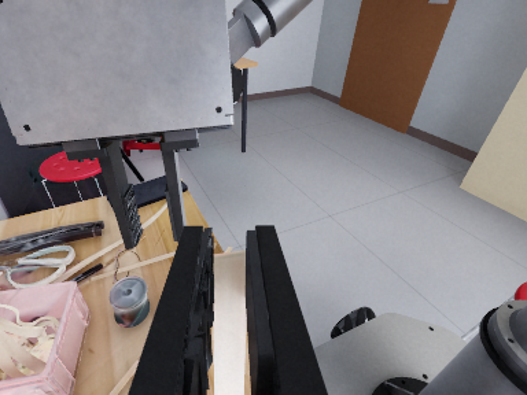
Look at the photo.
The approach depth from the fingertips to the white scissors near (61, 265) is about 259 mm.
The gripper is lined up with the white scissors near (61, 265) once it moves 256 mm left and 216 mm down.
